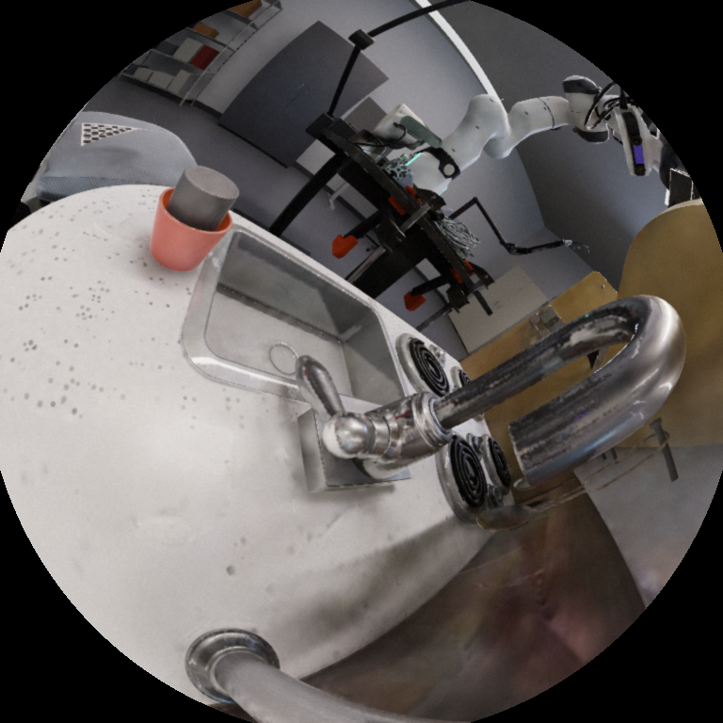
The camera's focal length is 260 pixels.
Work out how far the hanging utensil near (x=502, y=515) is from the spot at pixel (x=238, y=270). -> Going straight from the hanging utensil near (x=502, y=515) to the spot at pixel (x=238, y=270) covers 13 inches.
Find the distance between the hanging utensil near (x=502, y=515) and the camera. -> The distance between the lens and the hanging utensil near (x=502, y=515) is 6 inches.
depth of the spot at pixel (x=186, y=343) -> Measured from the camera, the spot at pixel (x=186, y=343) is 5 inches away.
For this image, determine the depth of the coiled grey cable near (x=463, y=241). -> Seen from the camera, the coiled grey cable near (x=463, y=241) lies at a depth of 22 inches.
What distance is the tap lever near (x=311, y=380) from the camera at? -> The tap lever near (x=311, y=380) is at a depth of 6 inches.
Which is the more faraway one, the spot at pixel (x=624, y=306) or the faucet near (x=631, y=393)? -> Comparing the spot at pixel (x=624, y=306) with the faucet near (x=631, y=393), the object at greater depth is the spot at pixel (x=624, y=306).
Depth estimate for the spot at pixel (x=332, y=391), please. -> In this image, the depth of the spot at pixel (x=332, y=391) is roughly 6 inches.
